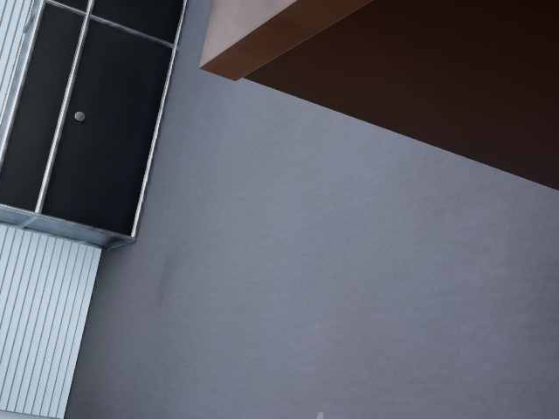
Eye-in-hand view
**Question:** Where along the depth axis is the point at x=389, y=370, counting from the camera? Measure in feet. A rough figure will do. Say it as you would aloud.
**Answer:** Four feet

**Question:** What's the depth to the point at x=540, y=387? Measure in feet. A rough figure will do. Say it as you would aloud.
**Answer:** Three feet

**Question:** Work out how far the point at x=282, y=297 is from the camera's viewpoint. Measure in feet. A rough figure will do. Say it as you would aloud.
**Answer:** Six feet

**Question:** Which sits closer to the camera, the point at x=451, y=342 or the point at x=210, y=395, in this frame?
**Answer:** The point at x=451, y=342

